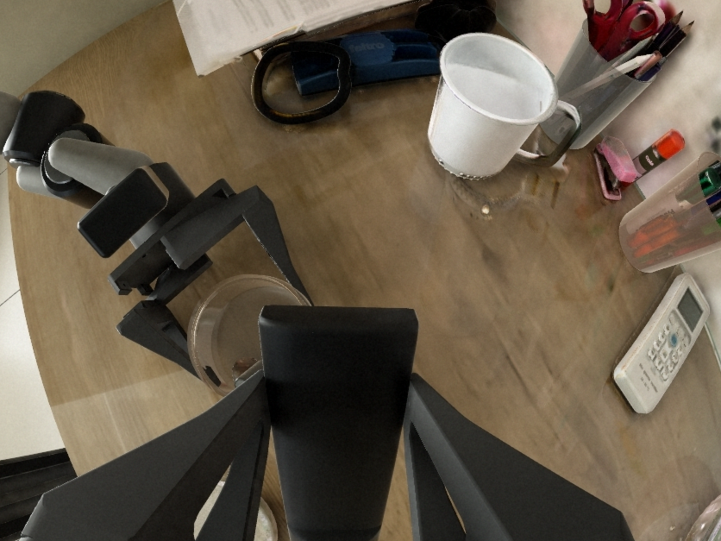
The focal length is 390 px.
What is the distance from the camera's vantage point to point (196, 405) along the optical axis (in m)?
0.263

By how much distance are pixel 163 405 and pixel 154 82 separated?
326 millimetres

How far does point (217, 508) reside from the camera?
0.261 ft

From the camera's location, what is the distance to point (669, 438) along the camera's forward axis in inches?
10.20

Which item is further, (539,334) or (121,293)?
(539,334)

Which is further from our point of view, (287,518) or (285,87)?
(285,87)

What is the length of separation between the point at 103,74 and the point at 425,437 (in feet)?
1.632

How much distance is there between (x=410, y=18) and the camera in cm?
36.6

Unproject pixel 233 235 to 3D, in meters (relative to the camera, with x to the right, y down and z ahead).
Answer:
(-0.102, -0.028, 0.297)

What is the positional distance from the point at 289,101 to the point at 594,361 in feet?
1.163

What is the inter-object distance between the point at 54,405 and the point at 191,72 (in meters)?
0.355

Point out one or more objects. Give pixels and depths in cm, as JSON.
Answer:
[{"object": "white mug", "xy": [520, 89], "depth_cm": 26.6}, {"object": "red scissors", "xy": [613, 34], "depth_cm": 21.9}, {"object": "white remote control", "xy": [682, 304], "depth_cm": 27.3}, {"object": "black block", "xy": [334, 484], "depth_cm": 11.7}, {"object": "clear pen cup", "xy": [647, 245], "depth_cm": 26.6}, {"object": "pink mini stapler", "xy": [611, 154], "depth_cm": 29.4}]

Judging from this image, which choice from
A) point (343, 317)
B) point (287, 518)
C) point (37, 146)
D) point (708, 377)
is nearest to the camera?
point (343, 317)

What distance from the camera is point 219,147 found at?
318mm

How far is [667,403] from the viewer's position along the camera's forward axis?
26.8cm

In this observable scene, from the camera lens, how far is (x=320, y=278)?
29.0 cm

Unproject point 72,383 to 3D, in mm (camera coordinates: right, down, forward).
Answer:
(-252, 98, 261)

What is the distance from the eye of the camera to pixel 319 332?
0.296 ft
